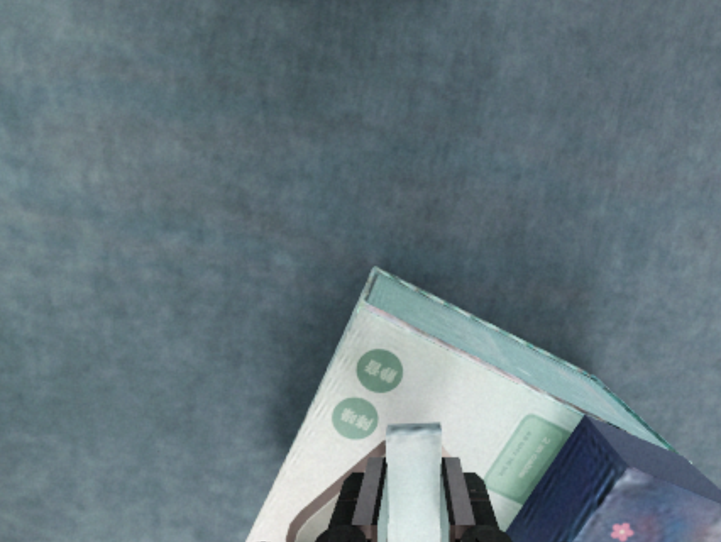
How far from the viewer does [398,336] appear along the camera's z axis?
0.153 meters

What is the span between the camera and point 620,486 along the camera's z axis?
11.1 cm

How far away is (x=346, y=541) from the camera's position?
8.2 cm

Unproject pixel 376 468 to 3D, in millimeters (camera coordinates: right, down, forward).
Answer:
(8, 65, 116)

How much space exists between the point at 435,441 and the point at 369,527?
3.5cm

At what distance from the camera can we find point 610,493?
0.112 m

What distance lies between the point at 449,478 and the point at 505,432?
57mm

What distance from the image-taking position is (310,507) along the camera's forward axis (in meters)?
0.167

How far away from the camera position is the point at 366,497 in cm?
10.2

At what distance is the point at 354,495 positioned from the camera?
109mm

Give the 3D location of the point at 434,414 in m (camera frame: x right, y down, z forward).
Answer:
(0.034, 0.064, 0.154)

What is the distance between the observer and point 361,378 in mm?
157

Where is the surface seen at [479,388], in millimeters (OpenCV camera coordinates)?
(52, 52, 150)

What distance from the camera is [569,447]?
143 mm

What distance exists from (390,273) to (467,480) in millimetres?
153
